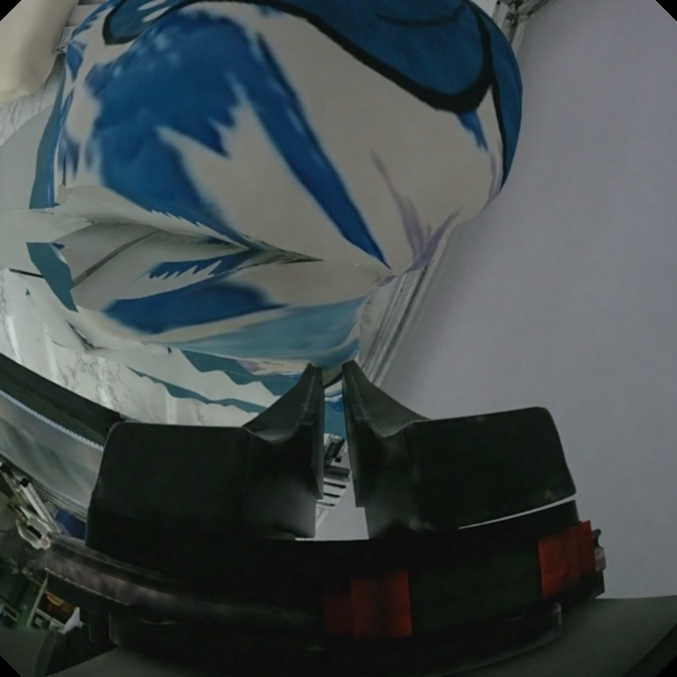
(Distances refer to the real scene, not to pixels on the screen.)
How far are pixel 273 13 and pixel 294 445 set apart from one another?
91mm

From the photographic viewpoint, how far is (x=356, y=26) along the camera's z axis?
47 mm

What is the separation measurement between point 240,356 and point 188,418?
37.4 centimetres

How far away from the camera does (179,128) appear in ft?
0.157

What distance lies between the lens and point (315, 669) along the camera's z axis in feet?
0.058

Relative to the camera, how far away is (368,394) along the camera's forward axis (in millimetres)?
97

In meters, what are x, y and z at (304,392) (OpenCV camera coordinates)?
(-0.011, 0.017, 0.100)

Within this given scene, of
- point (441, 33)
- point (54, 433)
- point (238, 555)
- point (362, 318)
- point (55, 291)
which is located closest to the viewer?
point (238, 555)

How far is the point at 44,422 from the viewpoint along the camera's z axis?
44.4 centimetres

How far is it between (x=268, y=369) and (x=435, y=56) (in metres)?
0.193

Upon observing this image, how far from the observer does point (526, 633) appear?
0.018 meters

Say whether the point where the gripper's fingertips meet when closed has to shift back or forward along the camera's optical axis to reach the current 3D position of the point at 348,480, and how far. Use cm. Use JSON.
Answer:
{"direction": "forward", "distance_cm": 33.5}

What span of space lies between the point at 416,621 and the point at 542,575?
0.014m

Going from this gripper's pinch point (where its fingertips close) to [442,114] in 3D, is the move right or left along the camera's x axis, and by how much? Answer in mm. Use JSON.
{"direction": "right", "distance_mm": 35}

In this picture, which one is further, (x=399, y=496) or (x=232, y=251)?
(x=232, y=251)

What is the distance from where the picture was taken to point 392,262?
0.097 m

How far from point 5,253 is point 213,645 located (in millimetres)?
295

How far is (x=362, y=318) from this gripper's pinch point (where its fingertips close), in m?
0.211

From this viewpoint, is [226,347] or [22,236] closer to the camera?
[226,347]

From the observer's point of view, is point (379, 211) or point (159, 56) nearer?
point (159, 56)

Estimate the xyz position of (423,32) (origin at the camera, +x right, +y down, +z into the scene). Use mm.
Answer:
(25, -90, 60)

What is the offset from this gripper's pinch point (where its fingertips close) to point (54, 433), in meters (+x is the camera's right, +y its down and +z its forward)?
(-0.585, 0.190, 0.314)

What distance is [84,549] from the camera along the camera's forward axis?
0.089 ft

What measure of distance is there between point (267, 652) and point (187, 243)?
99mm

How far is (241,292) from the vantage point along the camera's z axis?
0.076m

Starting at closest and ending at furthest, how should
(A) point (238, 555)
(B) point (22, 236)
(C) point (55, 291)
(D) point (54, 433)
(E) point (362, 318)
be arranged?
(A) point (238, 555), (C) point (55, 291), (B) point (22, 236), (E) point (362, 318), (D) point (54, 433)

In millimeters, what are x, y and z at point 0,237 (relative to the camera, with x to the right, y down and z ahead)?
(-252, -75, 133)
